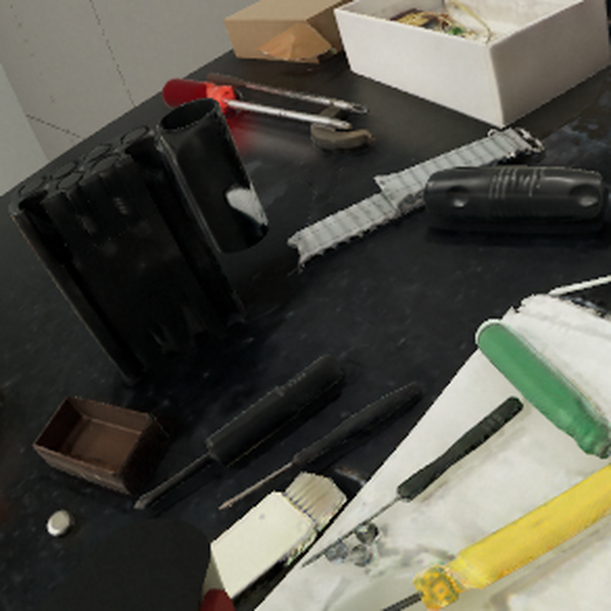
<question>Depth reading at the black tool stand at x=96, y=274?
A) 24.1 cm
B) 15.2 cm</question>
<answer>A)</answer>
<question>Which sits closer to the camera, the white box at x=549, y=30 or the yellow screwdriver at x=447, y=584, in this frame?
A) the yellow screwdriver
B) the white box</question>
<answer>A)</answer>
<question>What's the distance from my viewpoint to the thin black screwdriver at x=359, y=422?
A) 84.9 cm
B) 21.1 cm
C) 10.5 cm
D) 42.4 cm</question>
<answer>B)</answer>
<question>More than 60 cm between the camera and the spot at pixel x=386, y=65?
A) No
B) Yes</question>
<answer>A)</answer>
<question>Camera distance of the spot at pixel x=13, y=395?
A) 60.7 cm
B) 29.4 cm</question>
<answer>B)</answer>
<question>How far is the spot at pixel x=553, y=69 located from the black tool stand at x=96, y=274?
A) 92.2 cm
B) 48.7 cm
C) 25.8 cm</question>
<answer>C)</answer>
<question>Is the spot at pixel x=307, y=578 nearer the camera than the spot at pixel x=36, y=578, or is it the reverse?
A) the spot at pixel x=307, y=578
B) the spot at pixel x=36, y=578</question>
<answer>A)</answer>
